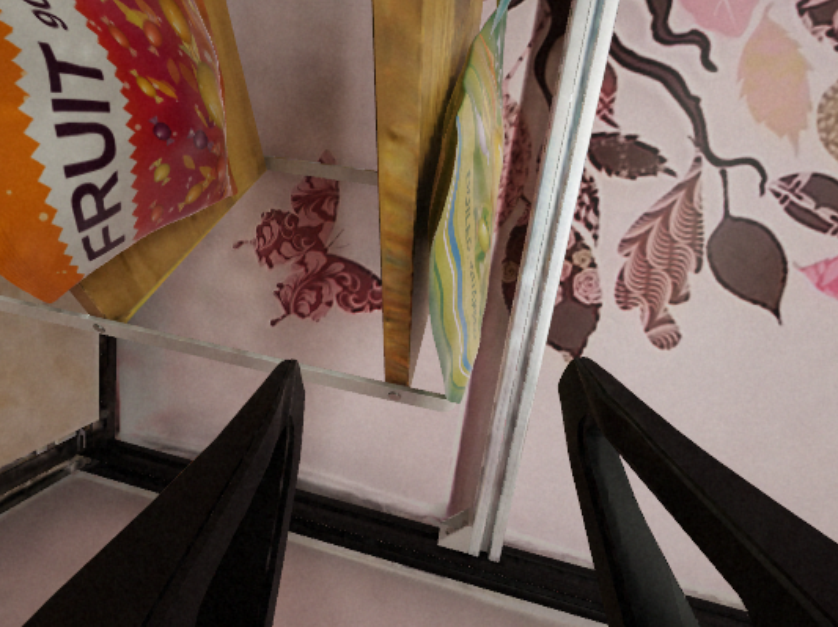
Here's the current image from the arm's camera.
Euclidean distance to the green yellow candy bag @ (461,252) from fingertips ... 6.7 centimetres
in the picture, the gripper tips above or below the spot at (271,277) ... Below
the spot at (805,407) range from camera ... 34.4 centimetres
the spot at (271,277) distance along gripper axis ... 28.1 centimetres
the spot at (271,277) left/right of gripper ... Left
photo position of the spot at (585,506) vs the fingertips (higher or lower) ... Lower
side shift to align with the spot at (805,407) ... 34.1 centimetres right
